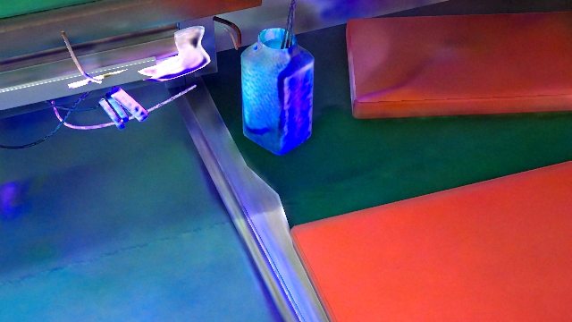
Taking depth into account, what's the distance between point (410, 240) and the small blue bottle seen at (270, 69)? Answer in cm. Reply in plain English.
Answer: Best guess: 22.2 centimeters.
At what distance from the camera does point (383, 43) appear? Answer in cm. Reply in plain English.
Answer: About 103.3 centimeters from the camera.
Is the small blue bottle seen at (270, 69) at less than 200 centimeters from the camera? Yes or no?
Answer: yes
distance camera point (390, 81)
Answer in cm. Reply in plain English.
Answer: Close to 97.5 centimeters.
please estimate depth for point (136, 148)
Answer in cm. Reply in plain English.
Answer: About 92.8 centimeters.
Give the depth of point (217, 91) relative to the camera. Answer in cm. Reply in plain English.
Answer: That's 100.2 centimeters.
